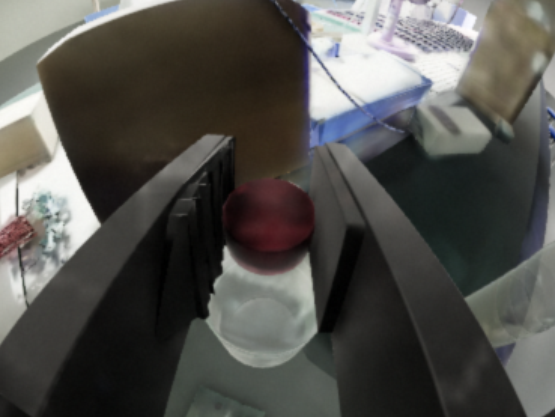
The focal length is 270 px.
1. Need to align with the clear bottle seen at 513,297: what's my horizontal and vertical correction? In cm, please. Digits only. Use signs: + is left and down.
[-18.1, +9.2]
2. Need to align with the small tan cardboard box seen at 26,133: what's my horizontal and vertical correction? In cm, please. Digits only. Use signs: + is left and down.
[+35.3, -0.8]
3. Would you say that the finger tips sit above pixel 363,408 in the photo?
yes
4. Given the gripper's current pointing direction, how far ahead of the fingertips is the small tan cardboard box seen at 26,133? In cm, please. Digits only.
17.9
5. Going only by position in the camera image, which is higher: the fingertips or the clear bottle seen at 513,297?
the fingertips
